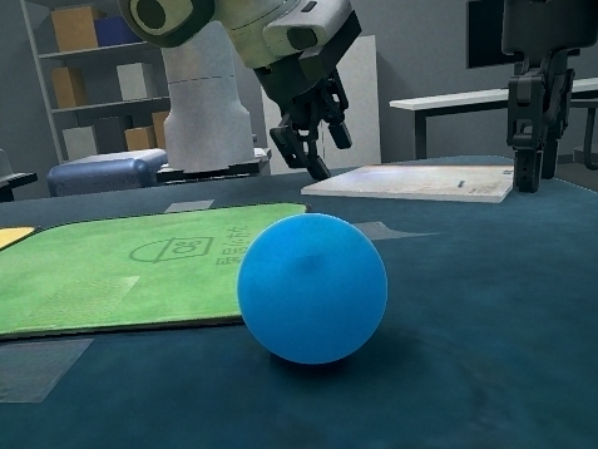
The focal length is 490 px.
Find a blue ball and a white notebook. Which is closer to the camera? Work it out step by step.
Blue ball: pixel (316, 282), depth ≈ 18.1 cm
White notebook: pixel (408, 188), depth ≈ 50.7 cm
Compare the depths: 18.1 < 50.7
Answer: blue ball
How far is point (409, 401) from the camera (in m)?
0.181
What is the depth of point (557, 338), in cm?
21.1
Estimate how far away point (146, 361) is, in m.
0.232
